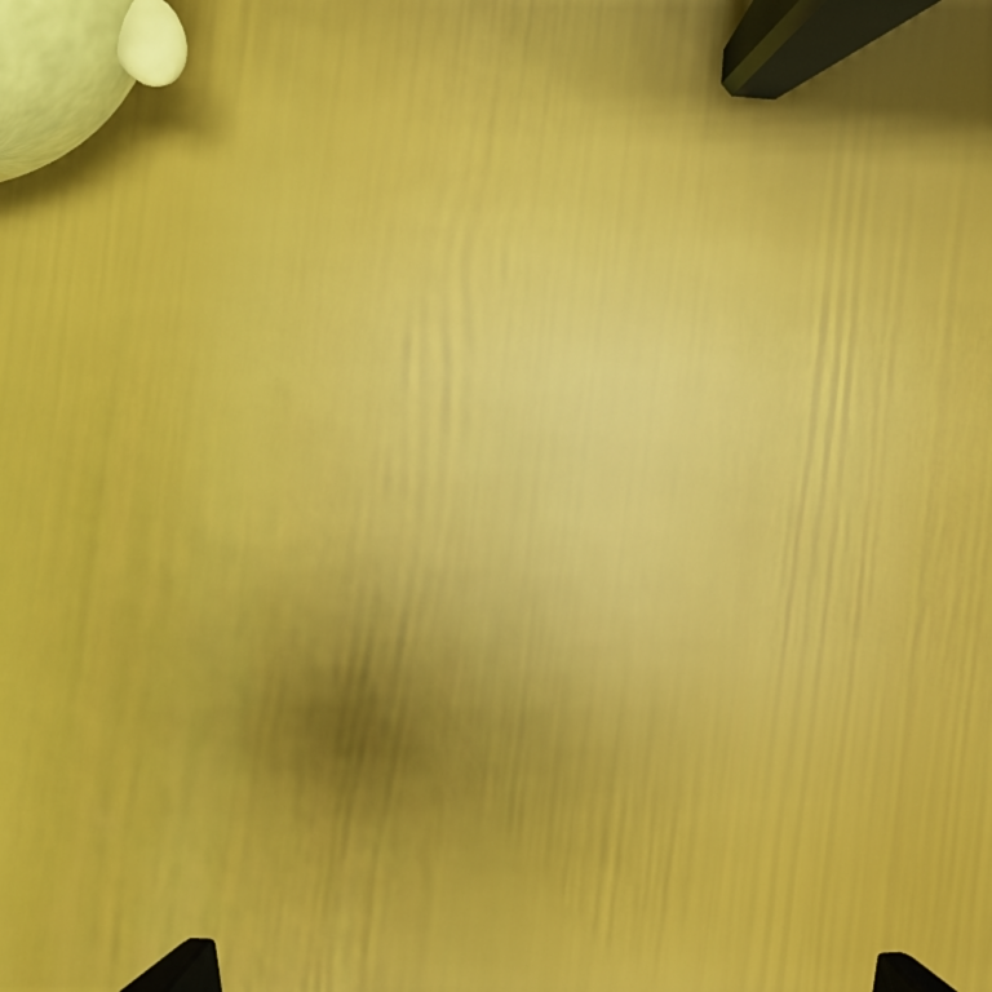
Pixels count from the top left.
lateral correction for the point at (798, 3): right
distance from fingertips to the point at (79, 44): 25.0cm
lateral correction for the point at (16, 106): 14.2cm left
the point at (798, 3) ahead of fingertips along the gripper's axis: 21.6cm
